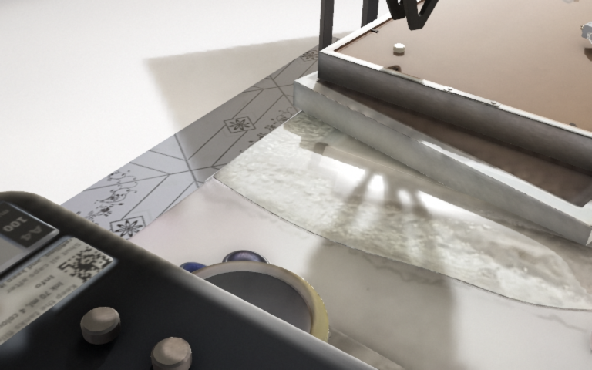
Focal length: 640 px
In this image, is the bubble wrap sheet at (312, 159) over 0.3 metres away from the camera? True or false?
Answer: true
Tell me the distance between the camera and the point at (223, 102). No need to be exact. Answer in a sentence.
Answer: I'd say 2.37 metres.
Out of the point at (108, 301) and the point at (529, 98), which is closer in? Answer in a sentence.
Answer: The point at (108, 301) is in front.
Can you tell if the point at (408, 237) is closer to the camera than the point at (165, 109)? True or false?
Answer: true
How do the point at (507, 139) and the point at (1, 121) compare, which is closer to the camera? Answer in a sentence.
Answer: That would be the point at (507, 139).
